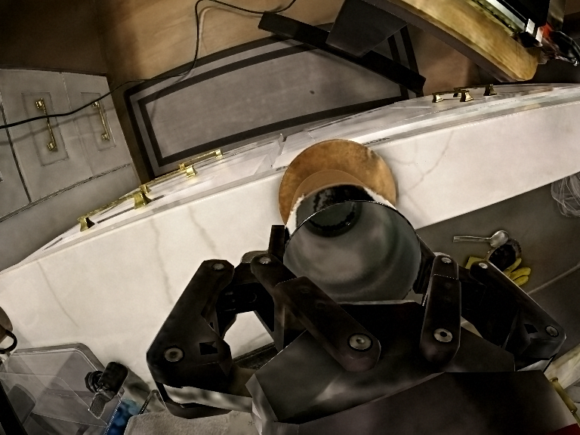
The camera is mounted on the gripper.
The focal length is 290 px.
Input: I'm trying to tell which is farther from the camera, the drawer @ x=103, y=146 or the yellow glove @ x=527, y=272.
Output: Comparing how far the drawer @ x=103, y=146 and the yellow glove @ x=527, y=272 are from the camera, the farther is the drawer.
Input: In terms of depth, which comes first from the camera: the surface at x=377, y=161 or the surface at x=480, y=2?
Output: The surface at x=377, y=161 and the surface at x=480, y=2 differ in depth, and the closer of them is the surface at x=377, y=161.
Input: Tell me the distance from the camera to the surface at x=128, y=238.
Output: The distance from the camera to the surface at x=128, y=238 is 10.2 inches.
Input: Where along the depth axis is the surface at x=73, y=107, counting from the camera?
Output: The surface at x=73, y=107 is at a depth of 28.1 inches.
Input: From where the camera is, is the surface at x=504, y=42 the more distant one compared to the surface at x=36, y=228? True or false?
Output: False.
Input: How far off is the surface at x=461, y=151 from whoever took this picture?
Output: The range from the camera to the surface at x=461, y=151 is 8.9 inches.
